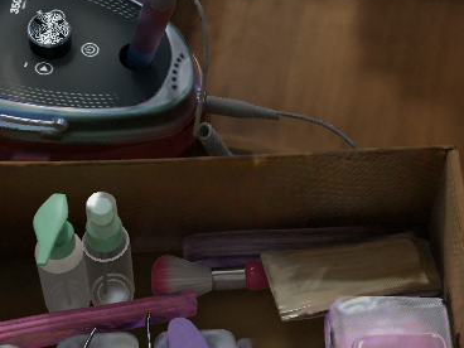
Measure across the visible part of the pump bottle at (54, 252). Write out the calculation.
Real size: about 2.8 cm
Endpoints: (35, 256), (82, 248)
Size in pixels = sqrt((82 - 35)^2 + (256 - 248)^2) = 48 px
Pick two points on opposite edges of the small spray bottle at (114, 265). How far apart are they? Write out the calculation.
Real size: about 2.8 cm
Endpoints: (85, 270), (132, 263)
Size in pixels = sqrt((132 - 85)^2 + (270 - 263)^2) = 48 px
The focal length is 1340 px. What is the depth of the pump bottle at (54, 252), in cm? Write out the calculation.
Distance from the camera = focal length * real size / size in pixels = 1340 * 2.8 / 48 = 78.2 cm
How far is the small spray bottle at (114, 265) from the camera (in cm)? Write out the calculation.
Distance from the camera = focal length * real size / size in pixels = 1340 * 2.8 / 48 = 78.2 cm
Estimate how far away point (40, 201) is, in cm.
83.3
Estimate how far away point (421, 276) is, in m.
0.867
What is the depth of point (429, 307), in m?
0.854
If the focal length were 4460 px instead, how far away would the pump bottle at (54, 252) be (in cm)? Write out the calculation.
Distance from the camera = focal length * real size / size in pixels = 4460 * 2.8 / 48 = 260.2 cm
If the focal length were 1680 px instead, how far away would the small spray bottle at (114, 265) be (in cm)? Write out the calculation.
Distance from the camera = focal length * real size / size in pixels = 1680 * 2.8 / 48 = 98.0 cm
